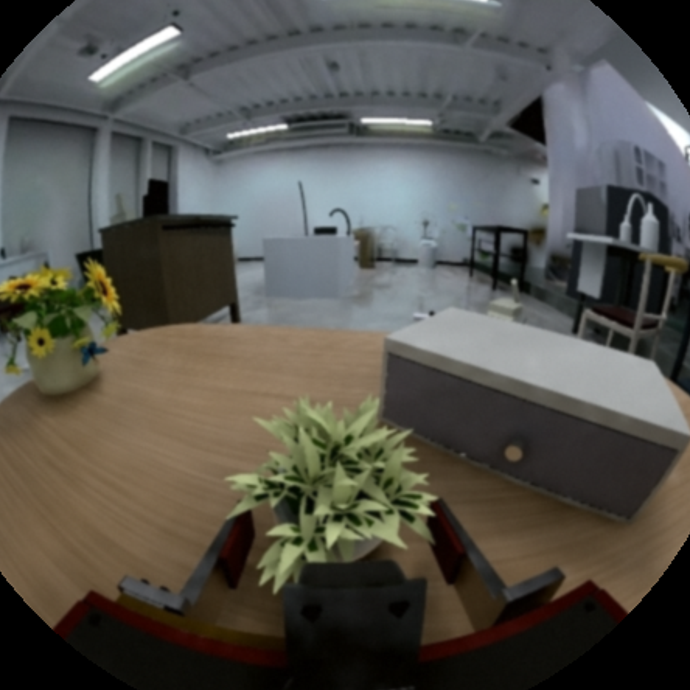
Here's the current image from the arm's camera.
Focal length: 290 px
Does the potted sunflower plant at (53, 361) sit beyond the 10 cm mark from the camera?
Yes

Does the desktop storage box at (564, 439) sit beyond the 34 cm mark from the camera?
No

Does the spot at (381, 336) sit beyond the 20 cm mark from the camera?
Yes

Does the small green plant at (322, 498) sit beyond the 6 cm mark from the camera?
Yes

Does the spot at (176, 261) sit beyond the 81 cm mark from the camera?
Yes

